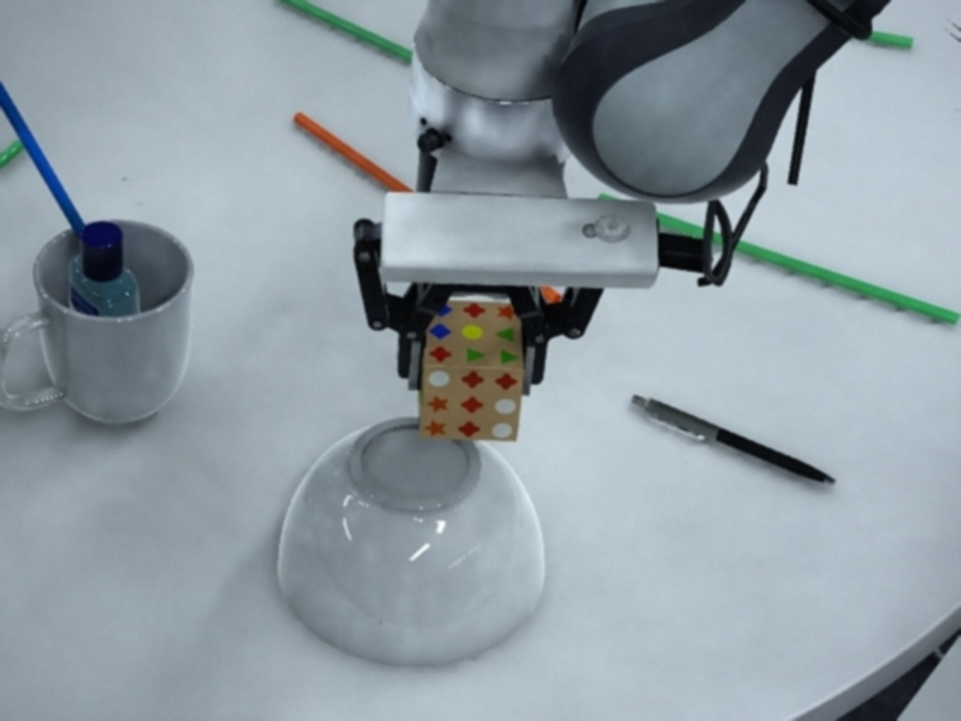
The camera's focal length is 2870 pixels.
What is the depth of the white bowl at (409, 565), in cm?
159.8
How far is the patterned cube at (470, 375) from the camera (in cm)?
157.1
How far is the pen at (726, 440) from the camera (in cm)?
176.9
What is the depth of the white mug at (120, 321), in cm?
167.7
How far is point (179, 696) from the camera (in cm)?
155.1
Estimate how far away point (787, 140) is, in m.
1.96
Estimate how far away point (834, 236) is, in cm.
188.0
